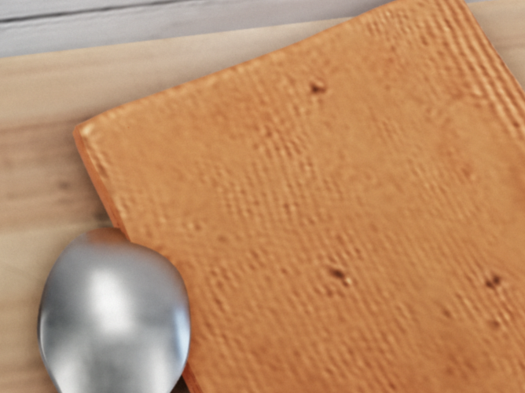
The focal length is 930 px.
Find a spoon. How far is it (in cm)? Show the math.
Pixel: (89, 304)
Endpoints: (44, 366), (185, 366)
Size in pixels = 185 - 44 = 141 px
Physical size ≈ 2.7 cm
Depth = focal length × physical size / size in pixels = 930 × 2.7 / 141 = 17.8 cm
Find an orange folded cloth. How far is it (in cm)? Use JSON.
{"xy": [324, 288], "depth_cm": 19.4}
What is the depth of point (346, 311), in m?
0.192
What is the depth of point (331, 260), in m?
0.197
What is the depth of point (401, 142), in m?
0.210
